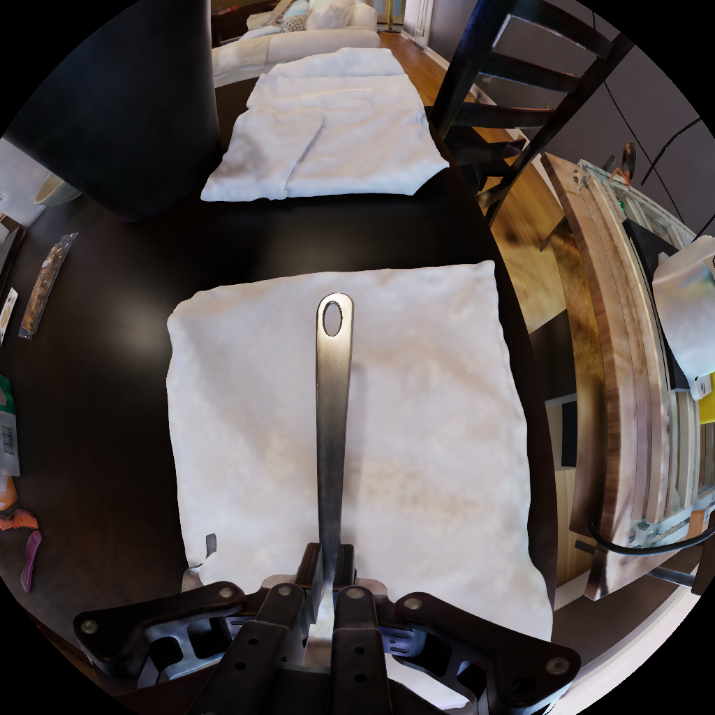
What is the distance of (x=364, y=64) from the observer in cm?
30.1

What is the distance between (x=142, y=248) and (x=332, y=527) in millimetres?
314

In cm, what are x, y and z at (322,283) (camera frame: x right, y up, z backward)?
(-2.5, 5.4, -20.3)

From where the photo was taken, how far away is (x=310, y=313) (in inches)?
7.72

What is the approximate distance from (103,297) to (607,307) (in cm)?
54.3

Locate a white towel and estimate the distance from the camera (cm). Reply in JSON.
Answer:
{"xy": [367, 141], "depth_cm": 25.5}

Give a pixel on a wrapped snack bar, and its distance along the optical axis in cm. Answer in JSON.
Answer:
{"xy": [45, 276], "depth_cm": 20.9}

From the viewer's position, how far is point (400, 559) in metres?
0.141

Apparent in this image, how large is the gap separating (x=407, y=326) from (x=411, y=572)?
16.3 cm

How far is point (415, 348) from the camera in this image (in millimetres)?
194

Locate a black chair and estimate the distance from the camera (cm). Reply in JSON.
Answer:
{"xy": [456, 86], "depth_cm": 30.3}

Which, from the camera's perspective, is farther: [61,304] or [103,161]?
[61,304]

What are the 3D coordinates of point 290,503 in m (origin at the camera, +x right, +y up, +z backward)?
(-0.039, -0.085, -0.151)

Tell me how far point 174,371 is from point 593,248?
44.0 centimetres

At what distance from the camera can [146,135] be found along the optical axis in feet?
0.485

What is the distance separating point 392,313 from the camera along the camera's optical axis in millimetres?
204

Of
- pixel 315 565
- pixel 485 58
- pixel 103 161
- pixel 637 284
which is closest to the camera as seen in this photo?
pixel 315 565

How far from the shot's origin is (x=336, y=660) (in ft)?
0.128

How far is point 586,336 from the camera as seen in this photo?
0.260 m

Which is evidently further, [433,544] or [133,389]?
[133,389]
